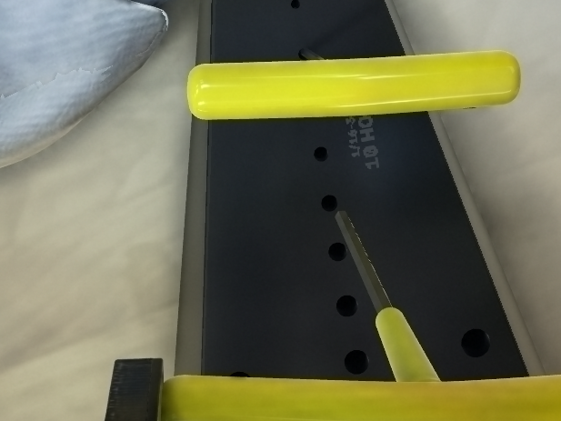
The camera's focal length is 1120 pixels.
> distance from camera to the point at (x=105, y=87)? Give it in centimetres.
34.7
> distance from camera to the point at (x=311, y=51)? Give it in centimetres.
33.9
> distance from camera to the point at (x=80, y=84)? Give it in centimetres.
34.0
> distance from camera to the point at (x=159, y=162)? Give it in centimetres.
37.7
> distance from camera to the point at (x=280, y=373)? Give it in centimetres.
36.3
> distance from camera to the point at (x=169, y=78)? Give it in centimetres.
36.8
